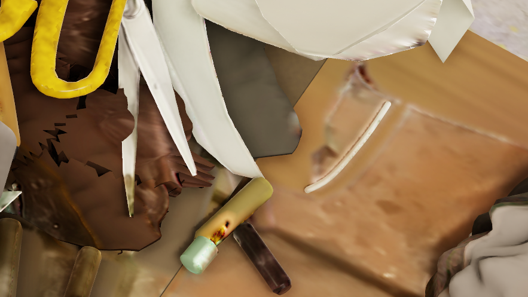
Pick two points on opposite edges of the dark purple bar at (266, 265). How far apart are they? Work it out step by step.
Real span ≈ 4.6 cm
Endpoints: (238, 225), (286, 292)
Apparent span = √((286 − 238)² + (292 − 225)²) = 82 px
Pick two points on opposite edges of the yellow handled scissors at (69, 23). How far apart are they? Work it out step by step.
Real span ≈ 4.6 cm
Endpoints: (36, 20), (119, 29)
Apparent span = √((119 − 36)² + (29 − 20)²) = 83 px
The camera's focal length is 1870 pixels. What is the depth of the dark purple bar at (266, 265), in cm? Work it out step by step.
Depth = focal length × real span ÷ apparent span = 1870 × 4.6 ÷ 82 = 104.9 cm
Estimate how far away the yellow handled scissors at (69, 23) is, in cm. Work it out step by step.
Depth = focal length × real span ÷ apparent span = 1870 × 4.6 ÷ 83 = 103.6 cm
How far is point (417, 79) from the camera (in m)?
1.107
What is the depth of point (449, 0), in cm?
109.0
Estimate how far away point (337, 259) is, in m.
1.045
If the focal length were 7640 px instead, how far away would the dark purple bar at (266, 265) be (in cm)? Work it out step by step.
Depth = focal length × real span ÷ apparent span = 7640 × 4.6 ÷ 82 = 428.6 cm
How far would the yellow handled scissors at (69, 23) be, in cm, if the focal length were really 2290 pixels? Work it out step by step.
Depth = focal length × real span ÷ apparent span = 2290 × 4.6 ÷ 83 = 126.9 cm
